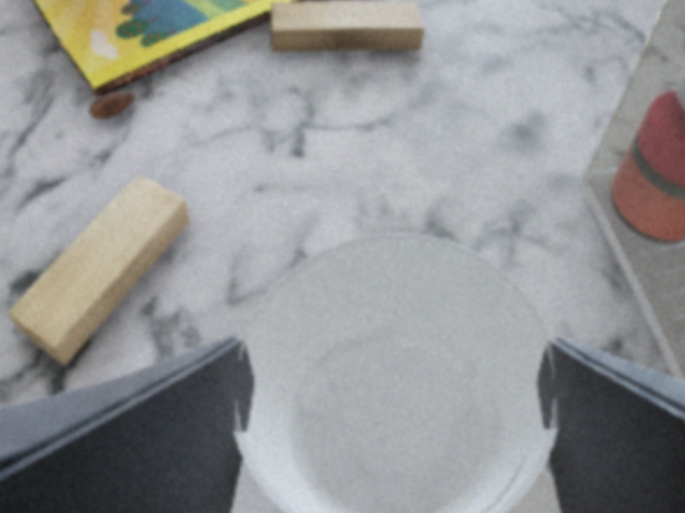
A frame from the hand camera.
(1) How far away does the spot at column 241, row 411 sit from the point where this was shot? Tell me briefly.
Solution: About 4.0 inches.
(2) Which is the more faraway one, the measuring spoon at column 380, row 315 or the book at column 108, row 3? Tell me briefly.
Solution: The book, I'd say.
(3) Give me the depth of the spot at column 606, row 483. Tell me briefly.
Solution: That's 2.8 inches.
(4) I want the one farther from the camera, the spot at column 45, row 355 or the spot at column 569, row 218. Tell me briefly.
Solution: the spot at column 569, row 218
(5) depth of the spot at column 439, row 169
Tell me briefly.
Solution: Depth: 11.4 inches.
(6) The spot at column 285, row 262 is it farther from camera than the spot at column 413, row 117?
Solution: No
